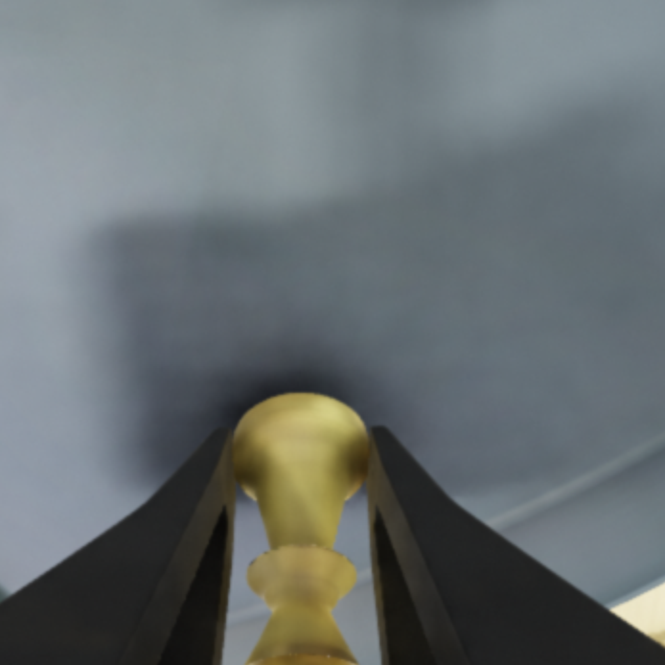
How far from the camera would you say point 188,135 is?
98 mm

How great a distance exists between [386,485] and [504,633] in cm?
4.1

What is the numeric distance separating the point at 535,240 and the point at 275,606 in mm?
77

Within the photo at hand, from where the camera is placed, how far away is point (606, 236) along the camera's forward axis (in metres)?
0.112

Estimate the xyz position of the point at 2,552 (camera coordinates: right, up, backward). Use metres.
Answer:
(-0.091, -0.065, -0.154)

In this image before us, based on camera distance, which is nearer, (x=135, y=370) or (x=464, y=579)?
(x=464, y=579)

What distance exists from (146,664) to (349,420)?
0.064m

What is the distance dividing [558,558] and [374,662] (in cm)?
5.4

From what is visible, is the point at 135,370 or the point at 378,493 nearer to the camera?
the point at 378,493

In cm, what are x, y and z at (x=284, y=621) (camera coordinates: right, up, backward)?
(-0.6, -4.1, -8.3)

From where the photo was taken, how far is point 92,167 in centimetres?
9.9

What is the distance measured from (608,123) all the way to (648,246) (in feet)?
0.091

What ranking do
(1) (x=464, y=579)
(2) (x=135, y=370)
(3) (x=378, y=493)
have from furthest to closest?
1. (2) (x=135, y=370)
2. (3) (x=378, y=493)
3. (1) (x=464, y=579)

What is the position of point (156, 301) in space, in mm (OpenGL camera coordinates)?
(-33, 5, -114)

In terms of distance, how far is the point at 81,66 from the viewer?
0.090 meters

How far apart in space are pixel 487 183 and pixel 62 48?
0.076m

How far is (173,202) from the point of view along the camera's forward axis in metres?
0.104

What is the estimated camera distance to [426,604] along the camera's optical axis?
6.7cm

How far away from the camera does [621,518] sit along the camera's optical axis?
0.140 m

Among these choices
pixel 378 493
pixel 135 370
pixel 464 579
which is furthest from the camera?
pixel 135 370

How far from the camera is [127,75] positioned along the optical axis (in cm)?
9.2

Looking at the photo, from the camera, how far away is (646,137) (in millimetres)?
102
